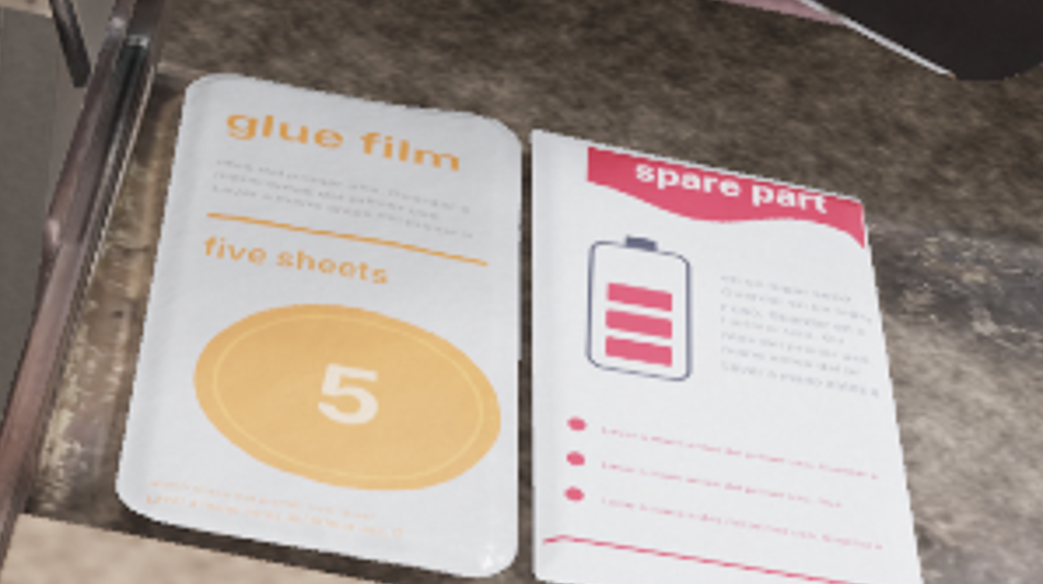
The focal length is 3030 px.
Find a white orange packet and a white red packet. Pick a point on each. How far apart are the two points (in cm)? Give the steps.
White orange packet: pixel (295, 354), depth ≈ 71.3 cm
White red packet: pixel (708, 281), depth ≈ 76.5 cm
Gap across the image ≈ 10.3 cm
Depth gap = 76.5 − 71.3 = 5.2 cm
Total distance = √(gap across the image² + depth gap²) = √(10.3² + 5.2²) = 11.5 cm
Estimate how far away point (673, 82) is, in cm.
84.4
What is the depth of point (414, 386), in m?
0.71
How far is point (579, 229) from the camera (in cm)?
77.0
